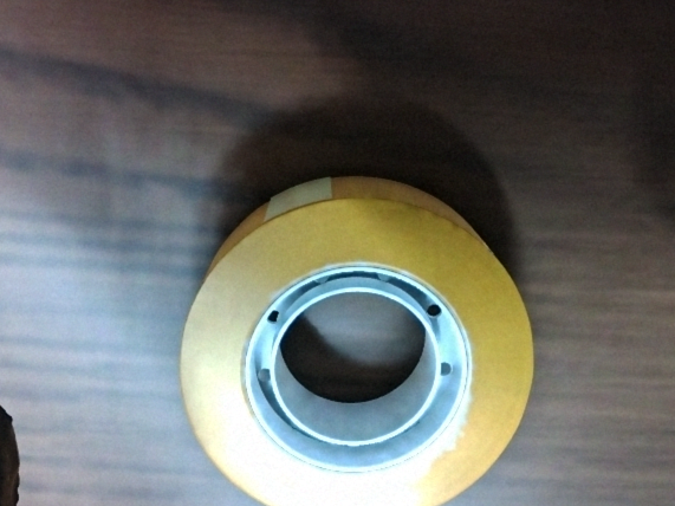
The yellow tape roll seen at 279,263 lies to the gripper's left.
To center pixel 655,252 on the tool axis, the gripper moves 2.0 in to the right and 0.3 in up.
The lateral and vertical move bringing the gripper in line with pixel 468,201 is 0.7 in to the right and 0.7 in up.
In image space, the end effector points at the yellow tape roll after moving up.
